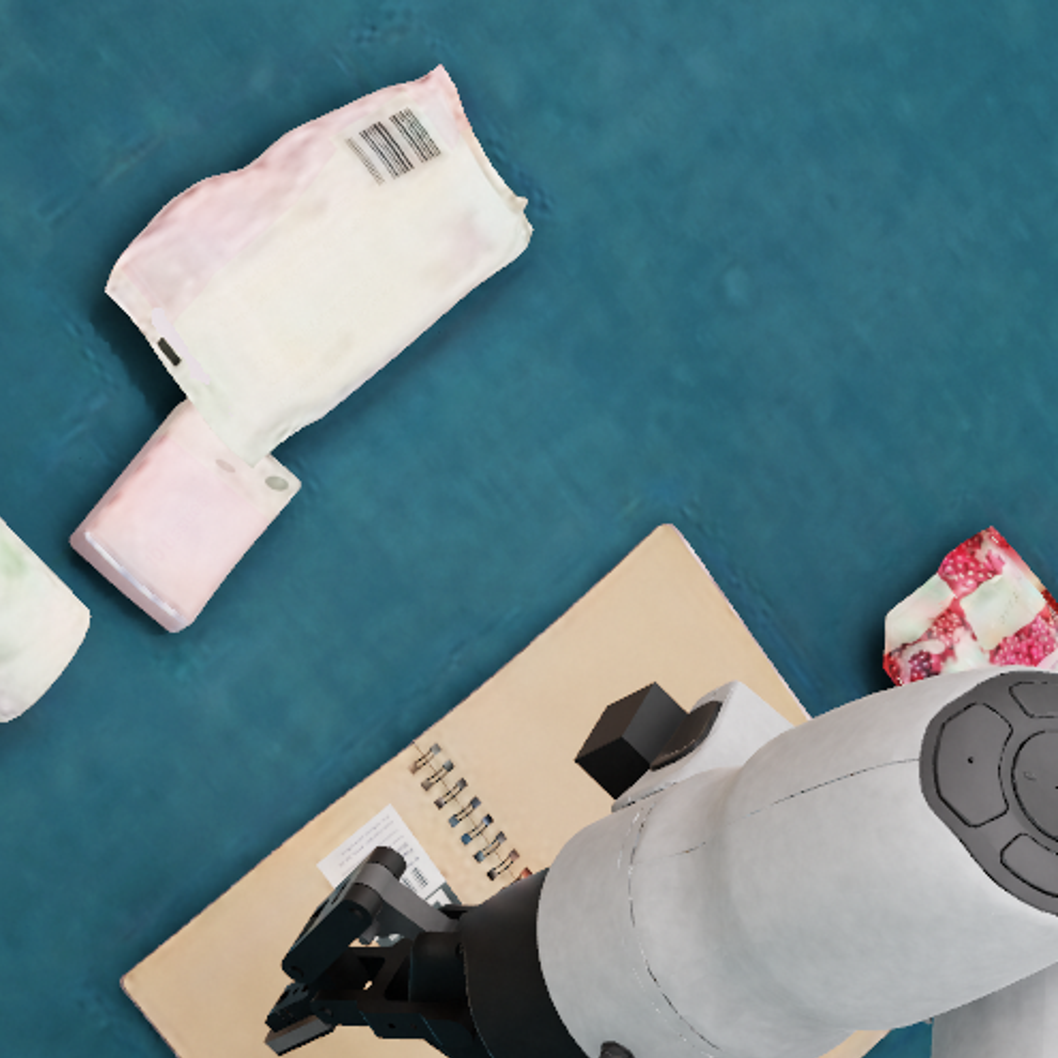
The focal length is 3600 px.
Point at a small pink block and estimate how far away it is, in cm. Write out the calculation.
Pixel: (197, 503)
Edge pixels: (121, 591), (234, 453)
Size in pixels = √((234 − 121)² + (591 − 453)²) = 178 px
True size ≈ 6.7 cm
Distance = focal length × true size / size in pixels = 3600 × 6.7 / 178 = 135.5 cm
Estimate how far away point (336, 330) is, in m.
1.362
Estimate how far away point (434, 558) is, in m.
1.395
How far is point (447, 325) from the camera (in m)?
1.414
